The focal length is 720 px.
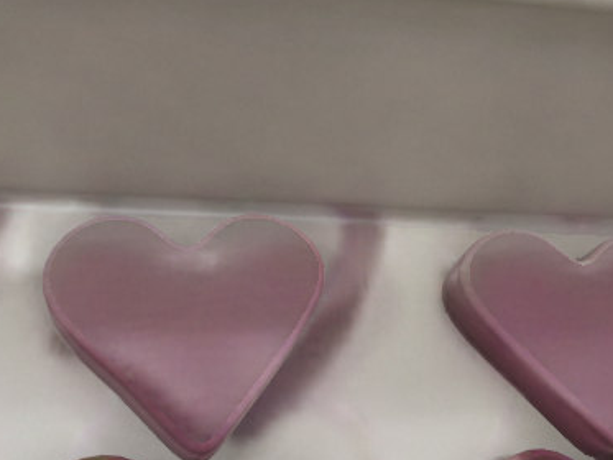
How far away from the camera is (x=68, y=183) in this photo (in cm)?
12.0

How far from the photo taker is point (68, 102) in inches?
4.21

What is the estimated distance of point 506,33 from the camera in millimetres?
108

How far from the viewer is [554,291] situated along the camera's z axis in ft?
0.41

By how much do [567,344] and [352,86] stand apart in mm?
56

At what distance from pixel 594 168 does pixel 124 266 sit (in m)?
0.09

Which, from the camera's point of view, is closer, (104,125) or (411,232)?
(104,125)

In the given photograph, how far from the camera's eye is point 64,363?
110mm

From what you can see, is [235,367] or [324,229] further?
[324,229]

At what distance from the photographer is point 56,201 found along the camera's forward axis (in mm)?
122

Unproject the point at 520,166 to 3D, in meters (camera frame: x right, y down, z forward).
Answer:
(0.038, -0.011, 0.131)

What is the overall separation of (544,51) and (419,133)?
23mm

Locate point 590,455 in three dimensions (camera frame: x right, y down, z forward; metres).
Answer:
(0.048, 0.038, 0.122)

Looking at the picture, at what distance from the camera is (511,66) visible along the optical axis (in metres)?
0.11

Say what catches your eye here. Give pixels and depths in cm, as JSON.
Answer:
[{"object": "purple heart cookie", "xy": [538, 301], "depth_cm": 12.4}]

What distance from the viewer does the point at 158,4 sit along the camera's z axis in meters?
0.10

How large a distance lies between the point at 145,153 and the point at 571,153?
7.5 centimetres
